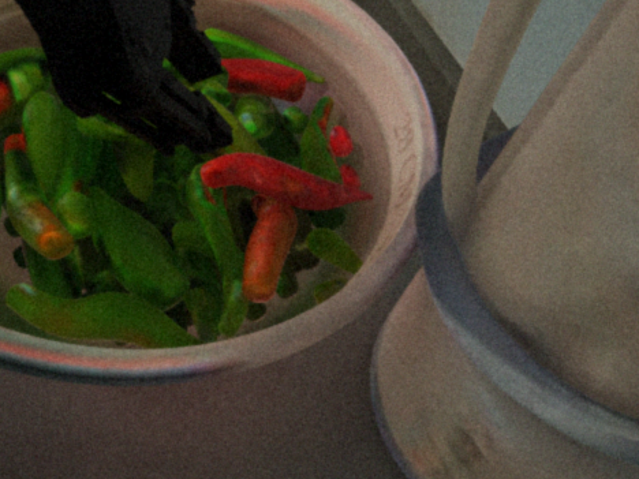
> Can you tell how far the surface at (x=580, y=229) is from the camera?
Approximately 6 inches.
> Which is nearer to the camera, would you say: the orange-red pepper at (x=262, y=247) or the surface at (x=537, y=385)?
The surface at (x=537, y=385) is nearer the lens.
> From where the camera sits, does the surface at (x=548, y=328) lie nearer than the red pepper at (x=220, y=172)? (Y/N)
Y
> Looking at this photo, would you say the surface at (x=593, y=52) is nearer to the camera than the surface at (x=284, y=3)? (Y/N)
Y
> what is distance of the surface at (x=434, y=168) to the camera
Close to 11 inches.
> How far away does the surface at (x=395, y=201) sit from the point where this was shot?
12 inches.
